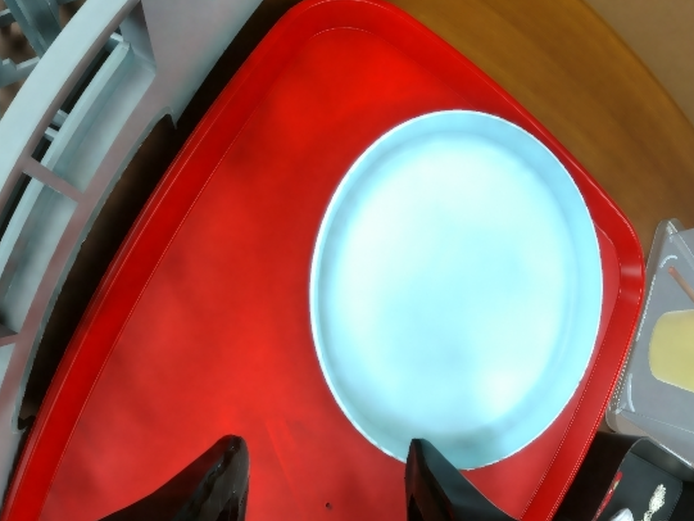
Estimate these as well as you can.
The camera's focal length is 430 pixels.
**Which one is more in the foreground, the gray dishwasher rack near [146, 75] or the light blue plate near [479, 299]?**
The gray dishwasher rack.

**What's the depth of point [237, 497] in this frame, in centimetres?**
Depth: 8.1 cm.

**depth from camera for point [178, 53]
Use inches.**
Roughly 5.3 in.

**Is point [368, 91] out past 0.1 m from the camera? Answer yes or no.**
yes

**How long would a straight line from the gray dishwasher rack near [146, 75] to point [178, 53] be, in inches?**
Estimated: 0.7 in.

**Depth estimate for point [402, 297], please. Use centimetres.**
The depth is 20.7 cm.

